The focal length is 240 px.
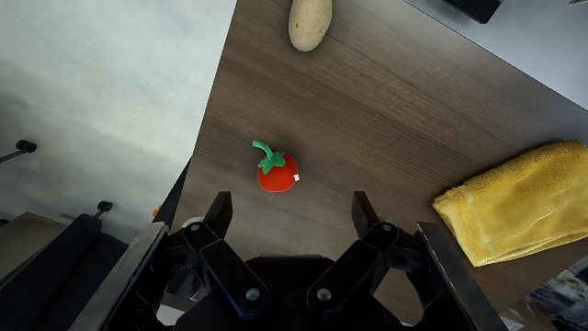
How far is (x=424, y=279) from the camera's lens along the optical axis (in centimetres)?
12.4

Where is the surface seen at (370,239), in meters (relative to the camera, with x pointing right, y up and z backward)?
(0.038, -0.037, -0.119)

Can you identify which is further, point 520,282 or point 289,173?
point 520,282

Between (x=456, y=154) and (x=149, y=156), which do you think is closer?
(x=456, y=154)

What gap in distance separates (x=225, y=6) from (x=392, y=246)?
1.000 meters

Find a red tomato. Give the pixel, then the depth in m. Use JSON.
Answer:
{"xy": [286, 173], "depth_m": 0.290}

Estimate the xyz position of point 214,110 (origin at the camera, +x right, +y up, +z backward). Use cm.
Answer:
(-10.1, 7.0, -30.5)

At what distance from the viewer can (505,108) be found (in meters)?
0.288

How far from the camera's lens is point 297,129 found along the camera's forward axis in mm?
312

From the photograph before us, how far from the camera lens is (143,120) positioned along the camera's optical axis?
1.072 meters

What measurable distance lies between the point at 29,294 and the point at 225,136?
111.0cm

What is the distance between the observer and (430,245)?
0.358 feet

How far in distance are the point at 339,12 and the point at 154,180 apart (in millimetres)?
1247

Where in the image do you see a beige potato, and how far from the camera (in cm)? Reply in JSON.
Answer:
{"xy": [319, 16], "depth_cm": 22.3}

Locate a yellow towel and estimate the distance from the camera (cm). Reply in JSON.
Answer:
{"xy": [517, 212], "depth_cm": 33.2}

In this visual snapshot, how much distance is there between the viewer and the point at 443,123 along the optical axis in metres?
0.300

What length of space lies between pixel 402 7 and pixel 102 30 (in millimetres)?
1133

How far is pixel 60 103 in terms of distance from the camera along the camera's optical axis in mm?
1056

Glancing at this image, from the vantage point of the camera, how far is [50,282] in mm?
896
